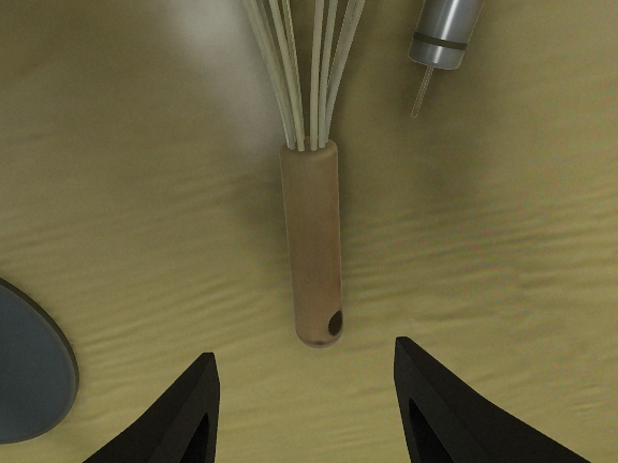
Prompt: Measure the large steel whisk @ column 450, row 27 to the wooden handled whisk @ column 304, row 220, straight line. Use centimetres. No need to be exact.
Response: 8

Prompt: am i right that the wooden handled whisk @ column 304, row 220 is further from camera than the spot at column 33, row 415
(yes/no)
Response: no

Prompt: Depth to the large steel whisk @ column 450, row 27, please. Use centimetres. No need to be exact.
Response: 14

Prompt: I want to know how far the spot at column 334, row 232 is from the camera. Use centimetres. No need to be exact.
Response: 17

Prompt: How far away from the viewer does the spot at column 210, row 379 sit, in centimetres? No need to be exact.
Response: 10

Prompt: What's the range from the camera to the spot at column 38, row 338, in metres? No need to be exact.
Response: 0.22

